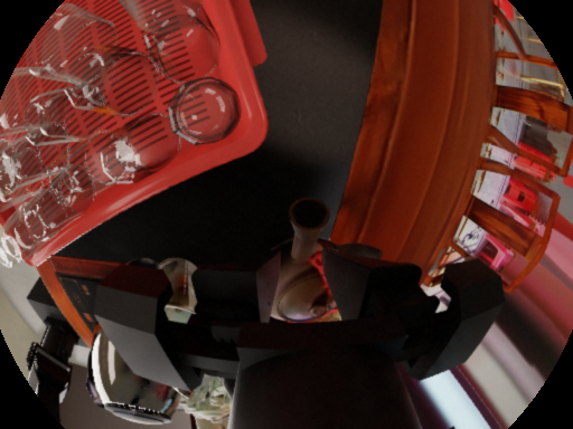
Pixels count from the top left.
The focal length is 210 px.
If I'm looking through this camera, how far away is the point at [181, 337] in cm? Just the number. 7.1
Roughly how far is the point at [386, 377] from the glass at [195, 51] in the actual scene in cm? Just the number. 14.4
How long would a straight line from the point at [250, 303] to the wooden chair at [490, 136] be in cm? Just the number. 91.8
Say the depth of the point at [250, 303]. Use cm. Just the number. 8.5
